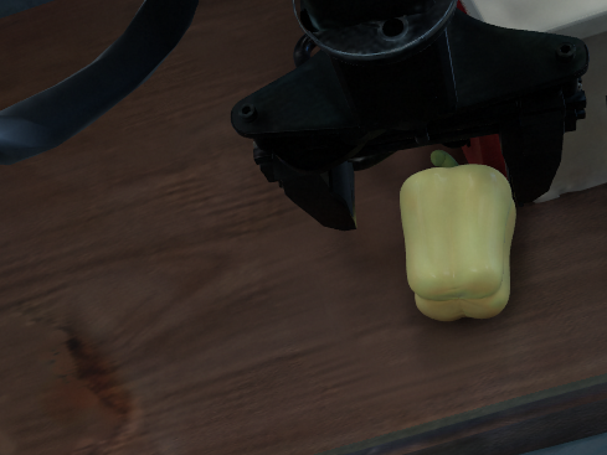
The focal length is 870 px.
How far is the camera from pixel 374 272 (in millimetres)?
378

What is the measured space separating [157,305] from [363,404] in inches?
4.46

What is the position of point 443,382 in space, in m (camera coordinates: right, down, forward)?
(0.054, 0.060, 0.336)

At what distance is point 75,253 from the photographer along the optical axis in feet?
1.43

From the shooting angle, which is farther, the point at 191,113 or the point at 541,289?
the point at 191,113

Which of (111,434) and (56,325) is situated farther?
(56,325)

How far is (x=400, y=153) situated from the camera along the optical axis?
418mm

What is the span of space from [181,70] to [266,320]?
7.62 inches

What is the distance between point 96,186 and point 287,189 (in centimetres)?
22.3

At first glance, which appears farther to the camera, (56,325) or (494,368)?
(56,325)

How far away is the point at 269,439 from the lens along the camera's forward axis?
0.34 metres

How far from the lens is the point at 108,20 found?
561 mm

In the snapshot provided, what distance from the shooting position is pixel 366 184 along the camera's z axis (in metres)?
0.41

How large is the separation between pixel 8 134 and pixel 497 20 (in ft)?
0.81

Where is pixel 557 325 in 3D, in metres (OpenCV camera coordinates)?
(0.099, 0.038, 0.338)

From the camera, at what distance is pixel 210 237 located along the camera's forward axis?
417 millimetres

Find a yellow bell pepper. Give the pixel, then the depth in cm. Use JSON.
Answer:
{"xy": [456, 211], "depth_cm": 33.5}

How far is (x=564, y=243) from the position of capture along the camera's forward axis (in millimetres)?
361
